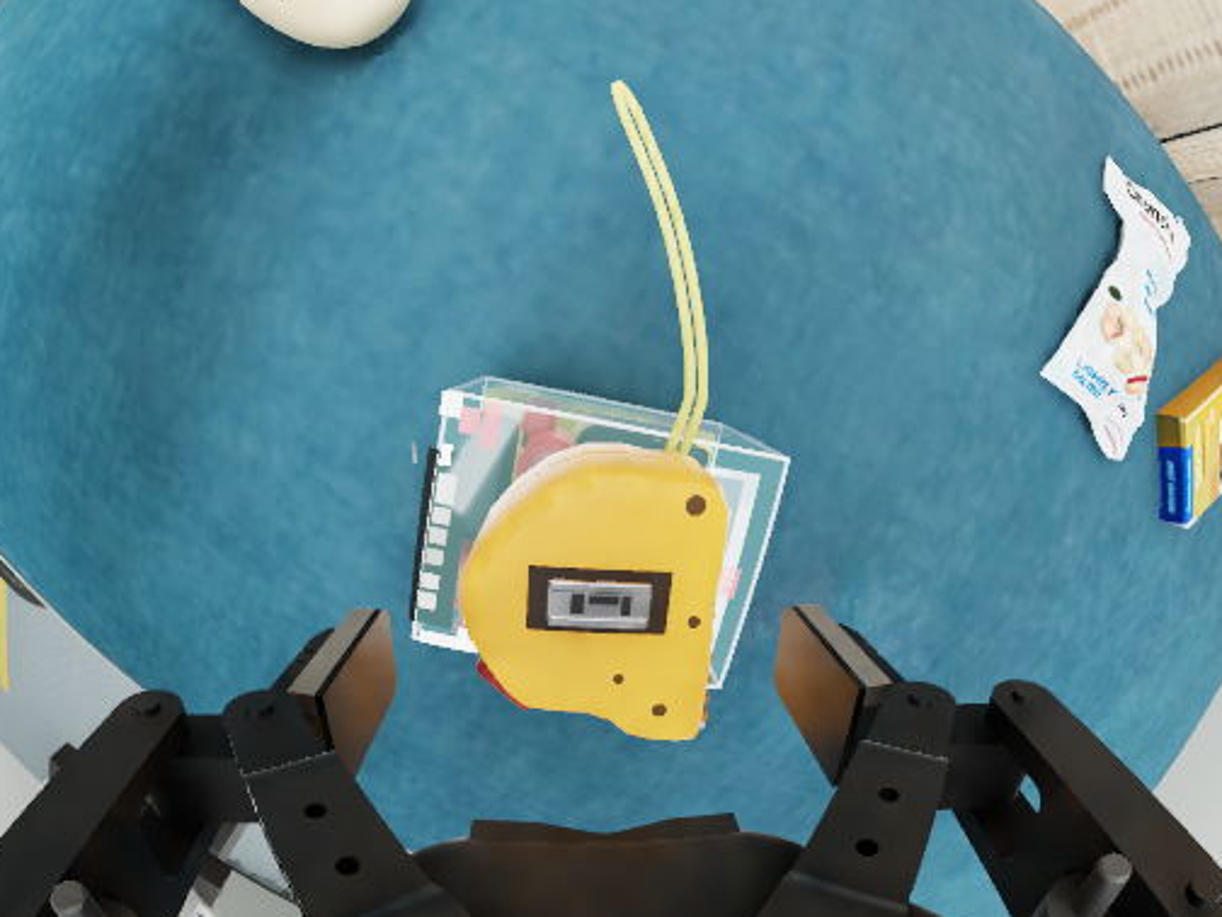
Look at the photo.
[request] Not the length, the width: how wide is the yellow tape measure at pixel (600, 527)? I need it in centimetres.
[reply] About 6.1 cm
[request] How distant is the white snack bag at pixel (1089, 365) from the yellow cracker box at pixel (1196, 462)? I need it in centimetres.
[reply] About 14.8 cm
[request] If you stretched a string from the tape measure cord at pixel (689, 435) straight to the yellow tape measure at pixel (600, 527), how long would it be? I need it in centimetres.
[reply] About 4.5 cm
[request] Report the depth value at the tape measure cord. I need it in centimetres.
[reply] About 15.9 cm
